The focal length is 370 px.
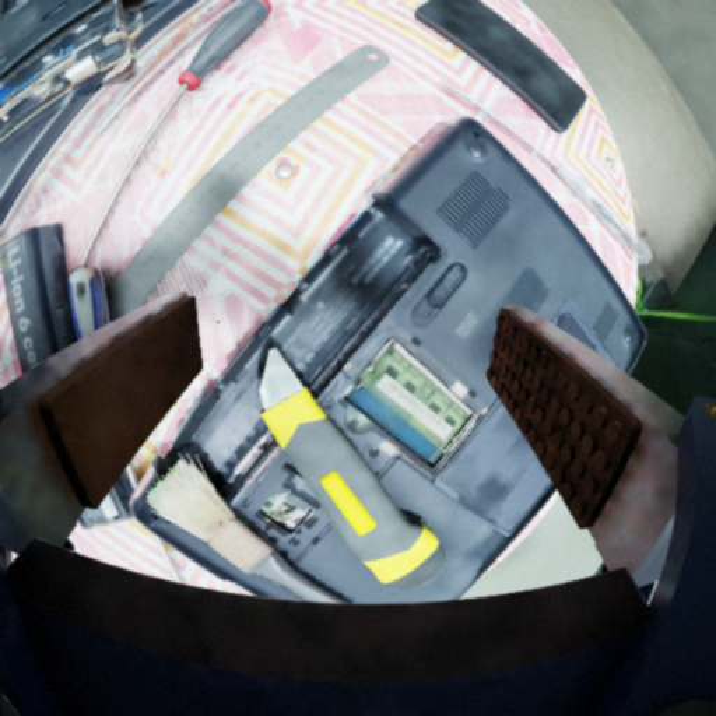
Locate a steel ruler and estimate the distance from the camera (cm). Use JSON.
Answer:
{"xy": [153, 263], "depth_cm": 19.6}

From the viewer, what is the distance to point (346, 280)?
0.204 metres

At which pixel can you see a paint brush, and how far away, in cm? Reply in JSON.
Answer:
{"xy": [189, 499], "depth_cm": 17.3}

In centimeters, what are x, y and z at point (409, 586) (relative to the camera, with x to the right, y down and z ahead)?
(3.1, 13.8, 19.1)

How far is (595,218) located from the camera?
247mm

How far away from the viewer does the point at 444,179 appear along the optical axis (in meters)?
0.191

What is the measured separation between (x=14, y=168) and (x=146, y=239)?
0.123 meters

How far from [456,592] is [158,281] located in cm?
28.8

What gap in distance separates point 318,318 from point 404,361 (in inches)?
2.12

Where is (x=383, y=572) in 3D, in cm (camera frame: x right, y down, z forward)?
(1.5, 12.2, 18.4)

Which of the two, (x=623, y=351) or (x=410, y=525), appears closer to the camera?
(x=410, y=525)

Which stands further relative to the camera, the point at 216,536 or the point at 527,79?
the point at 527,79

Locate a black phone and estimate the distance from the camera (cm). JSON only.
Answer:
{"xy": [533, 84], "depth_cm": 21.9}

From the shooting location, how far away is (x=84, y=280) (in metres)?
0.169

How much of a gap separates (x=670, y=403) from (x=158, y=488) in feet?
3.140

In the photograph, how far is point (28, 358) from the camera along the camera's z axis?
0.167m

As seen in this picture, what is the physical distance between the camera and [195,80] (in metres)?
0.175

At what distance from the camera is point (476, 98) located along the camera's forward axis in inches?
8.73

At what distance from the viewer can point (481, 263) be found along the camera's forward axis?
19.9cm
